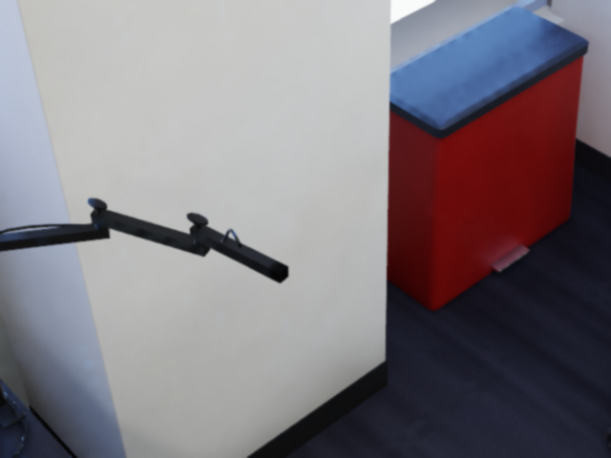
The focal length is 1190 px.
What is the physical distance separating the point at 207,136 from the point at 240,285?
1.424ft

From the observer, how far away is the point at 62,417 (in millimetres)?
2939

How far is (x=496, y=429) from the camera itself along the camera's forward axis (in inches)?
124.24

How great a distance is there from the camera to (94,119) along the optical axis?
83.09 inches

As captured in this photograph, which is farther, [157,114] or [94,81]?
[157,114]

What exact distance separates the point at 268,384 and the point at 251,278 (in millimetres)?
372

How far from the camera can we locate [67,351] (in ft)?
8.604

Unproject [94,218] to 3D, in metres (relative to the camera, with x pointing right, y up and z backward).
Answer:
(-0.328, 0.017, -1.841)

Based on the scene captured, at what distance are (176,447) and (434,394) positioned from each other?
81.9 cm

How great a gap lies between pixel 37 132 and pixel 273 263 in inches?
24.77

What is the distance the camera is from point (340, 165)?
266.0 cm

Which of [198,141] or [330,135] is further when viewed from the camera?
[330,135]

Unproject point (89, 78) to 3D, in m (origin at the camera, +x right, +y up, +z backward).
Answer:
(-0.375, 0.261, -2.057)

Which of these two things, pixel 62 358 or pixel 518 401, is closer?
pixel 62 358

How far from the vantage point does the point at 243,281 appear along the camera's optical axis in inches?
103.59

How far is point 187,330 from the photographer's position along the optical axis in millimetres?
2584

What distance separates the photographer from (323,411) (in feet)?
10.258
